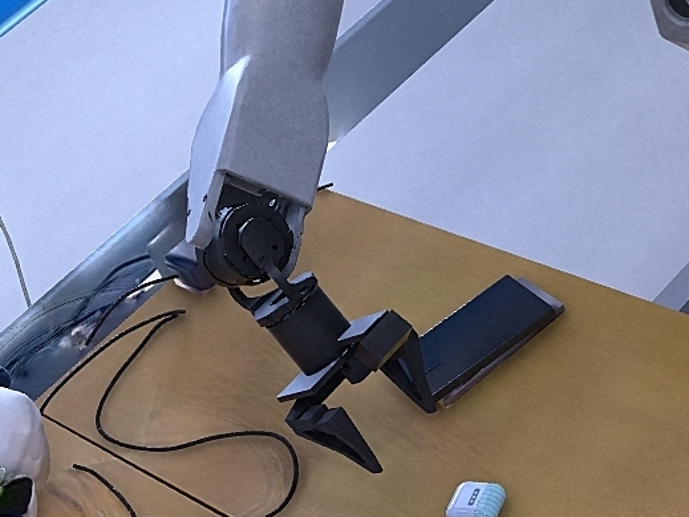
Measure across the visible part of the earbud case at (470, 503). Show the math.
Real size ≈ 4.6 cm
Opposite edges: (450, 501), (501, 507)
Size in pixels = √((501 - 450)² + (507 - 501)²) = 51 px
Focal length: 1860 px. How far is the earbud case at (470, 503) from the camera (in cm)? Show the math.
Distance = focal length × real size / size in pixels = 1860 × 4.6 / 51 = 167.8 cm
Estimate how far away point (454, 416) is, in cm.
172.7
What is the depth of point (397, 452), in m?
1.72
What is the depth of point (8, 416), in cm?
176.6
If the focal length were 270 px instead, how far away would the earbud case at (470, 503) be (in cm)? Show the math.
Distance = focal length × real size / size in pixels = 270 × 4.6 / 51 = 24.4 cm
